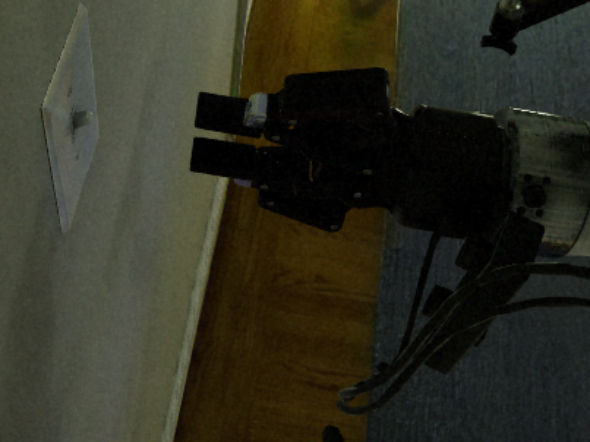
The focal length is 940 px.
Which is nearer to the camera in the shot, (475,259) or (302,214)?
(475,259)

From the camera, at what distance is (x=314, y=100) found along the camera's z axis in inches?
19.81

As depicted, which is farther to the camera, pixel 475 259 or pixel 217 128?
pixel 217 128

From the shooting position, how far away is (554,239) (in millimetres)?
542

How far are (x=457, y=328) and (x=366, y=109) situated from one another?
0.14 meters

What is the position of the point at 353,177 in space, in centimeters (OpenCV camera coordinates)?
(3.5, -2.6, 55.8)

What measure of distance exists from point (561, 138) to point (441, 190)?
0.255 ft

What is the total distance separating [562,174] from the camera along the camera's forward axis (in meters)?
0.53

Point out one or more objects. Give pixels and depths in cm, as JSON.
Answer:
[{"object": "light switch plate", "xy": [78, 90], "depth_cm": 57.2}]

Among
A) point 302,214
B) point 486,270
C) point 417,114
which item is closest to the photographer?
point 486,270

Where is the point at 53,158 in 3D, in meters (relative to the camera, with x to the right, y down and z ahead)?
(-0.137, -0.035, 0.544)

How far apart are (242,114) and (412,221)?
116 millimetres

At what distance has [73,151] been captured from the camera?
1.944 ft

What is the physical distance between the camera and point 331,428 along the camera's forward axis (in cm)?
52.8

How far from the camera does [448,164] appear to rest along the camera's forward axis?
0.53m

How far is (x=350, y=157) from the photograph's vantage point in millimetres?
531

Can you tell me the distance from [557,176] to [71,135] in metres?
0.29

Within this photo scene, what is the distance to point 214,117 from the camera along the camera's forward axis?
0.52 m
